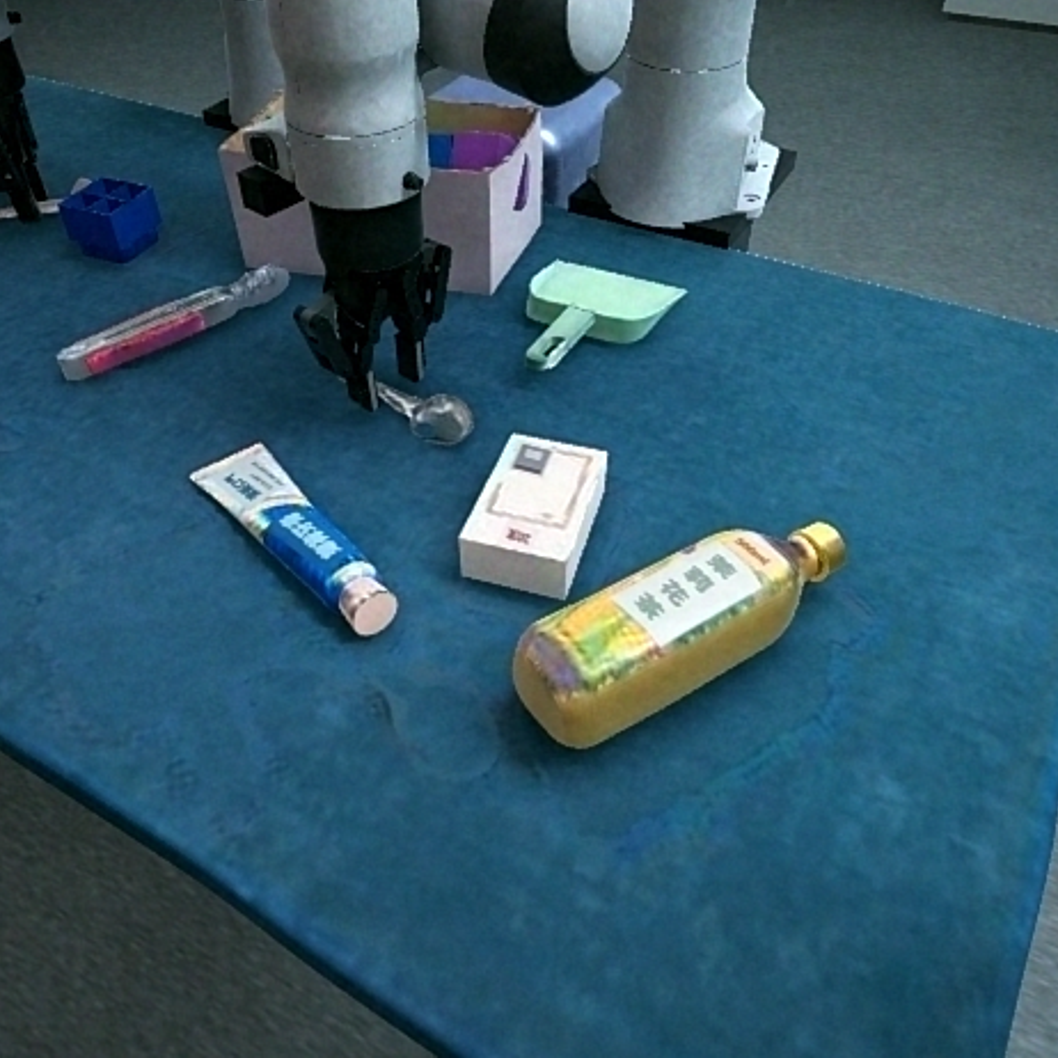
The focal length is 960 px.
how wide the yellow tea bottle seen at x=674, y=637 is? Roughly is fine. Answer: ~7 cm
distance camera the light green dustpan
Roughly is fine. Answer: ~84 cm
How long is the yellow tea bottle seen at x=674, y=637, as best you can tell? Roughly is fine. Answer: ~20 cm
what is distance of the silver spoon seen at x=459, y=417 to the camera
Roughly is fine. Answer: ~73 cm
